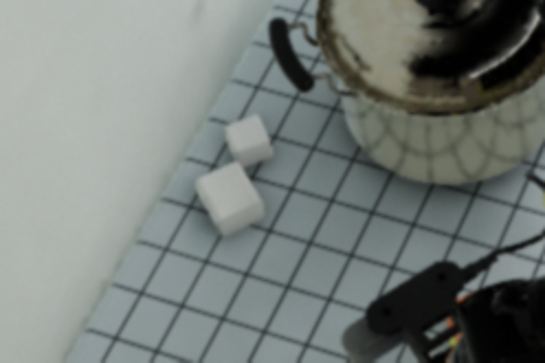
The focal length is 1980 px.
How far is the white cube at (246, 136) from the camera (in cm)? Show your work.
True size ≈ 3.9 cm
Edge pixels: (241, 121), (256, 162)
Size in the image = √((256 − 241)² + (162 − 121)²) = 44 px
Distance = focal length × true size ÷ size in the image = 1980 × 3.9 ÷ 44 = 175.5 cm
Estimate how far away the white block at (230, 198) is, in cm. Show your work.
True size ≈ 5.5 cm
Edge pixels: (215, 171), (246, 226)
Size in the image = √((246 − 215)² + (226 − 171)²) = 63 px
Distance = focal length × true size ÷ size in the image = 1980 × 5.5 ÷ 63 = 172.9 cm
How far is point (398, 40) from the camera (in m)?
1.63
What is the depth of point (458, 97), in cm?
162.5
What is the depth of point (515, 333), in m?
1.20
